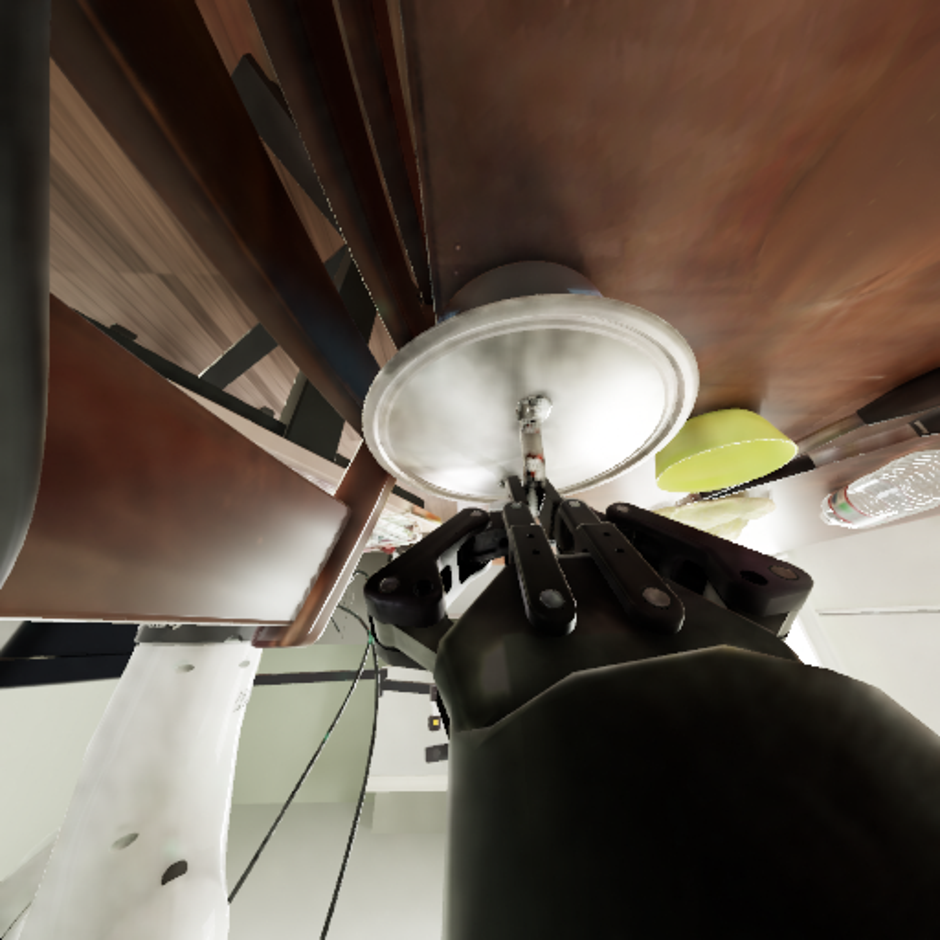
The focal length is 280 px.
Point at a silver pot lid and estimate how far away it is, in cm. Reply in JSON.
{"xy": [625, 368], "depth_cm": 13.0}
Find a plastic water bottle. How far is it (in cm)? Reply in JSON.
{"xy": [918, 491], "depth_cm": 34.6}
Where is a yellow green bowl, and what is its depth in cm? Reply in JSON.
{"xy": [715, 436], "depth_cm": 27.1}
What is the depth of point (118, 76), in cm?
7.9
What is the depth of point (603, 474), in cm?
22.4
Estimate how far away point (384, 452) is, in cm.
18.8
